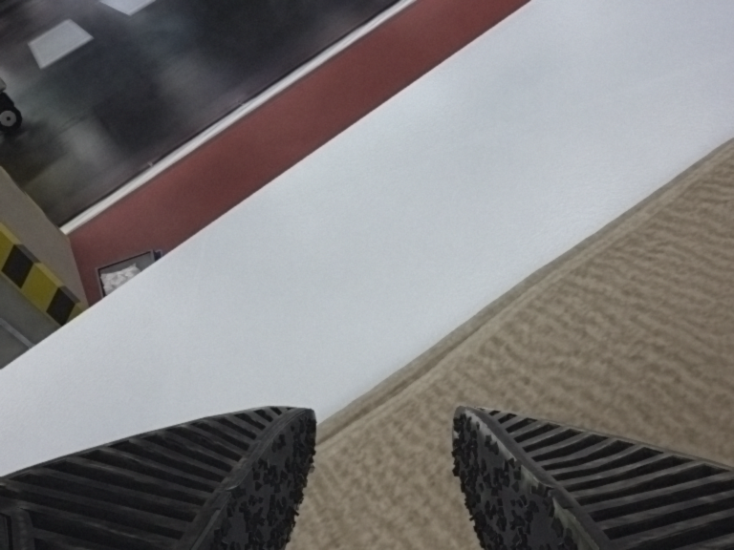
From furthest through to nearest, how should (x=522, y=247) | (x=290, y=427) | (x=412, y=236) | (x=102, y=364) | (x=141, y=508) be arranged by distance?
1. (x=102, y=364)
2. (x=412, y=236)
3. (x=522, y=247)
4. (x=290, y=427)
5. (x=141, y=508)

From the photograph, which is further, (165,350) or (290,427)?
(165,350)

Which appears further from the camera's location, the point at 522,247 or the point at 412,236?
the point at 412,236

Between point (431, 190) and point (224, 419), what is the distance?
32.6 centimetres

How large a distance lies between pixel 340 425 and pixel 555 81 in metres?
0.291

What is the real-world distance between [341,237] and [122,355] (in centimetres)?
16.2

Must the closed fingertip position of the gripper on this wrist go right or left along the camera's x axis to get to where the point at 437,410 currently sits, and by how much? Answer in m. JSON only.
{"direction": "right", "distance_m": 0.027}

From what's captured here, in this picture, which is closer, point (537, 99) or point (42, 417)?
point (42, 417)

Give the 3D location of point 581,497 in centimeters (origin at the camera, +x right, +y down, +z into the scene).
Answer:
(2.1, 2.2, 6.1)

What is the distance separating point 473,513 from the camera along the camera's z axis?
0.096 meters

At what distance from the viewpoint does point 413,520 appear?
0.236 metres

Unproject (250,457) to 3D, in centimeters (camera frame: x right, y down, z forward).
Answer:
(-1.4, 2.2, 7.4)

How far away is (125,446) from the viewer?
0.079 meters

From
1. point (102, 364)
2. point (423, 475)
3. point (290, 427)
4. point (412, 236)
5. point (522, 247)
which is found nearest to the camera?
point (290, 427)

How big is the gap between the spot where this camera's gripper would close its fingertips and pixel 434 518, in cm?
14.3

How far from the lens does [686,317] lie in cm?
25.0

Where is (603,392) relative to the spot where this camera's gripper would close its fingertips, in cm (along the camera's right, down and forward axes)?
(8.8, 1.7, 13.4)

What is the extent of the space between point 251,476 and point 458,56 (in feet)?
1.657

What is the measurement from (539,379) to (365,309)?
0.117 m

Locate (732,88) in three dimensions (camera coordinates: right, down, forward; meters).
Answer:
(0.209, -0.107, 0.358)

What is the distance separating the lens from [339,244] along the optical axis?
40.0 cm

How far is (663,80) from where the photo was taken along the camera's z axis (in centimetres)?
38.9

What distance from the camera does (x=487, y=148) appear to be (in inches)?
16.20

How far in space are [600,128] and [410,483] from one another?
0.251m

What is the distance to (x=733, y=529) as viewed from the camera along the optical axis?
0.058 meters

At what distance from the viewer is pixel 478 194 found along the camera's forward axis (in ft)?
1.249

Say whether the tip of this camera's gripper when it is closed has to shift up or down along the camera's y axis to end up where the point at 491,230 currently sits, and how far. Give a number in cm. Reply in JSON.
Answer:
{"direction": "up", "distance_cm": 5.3}
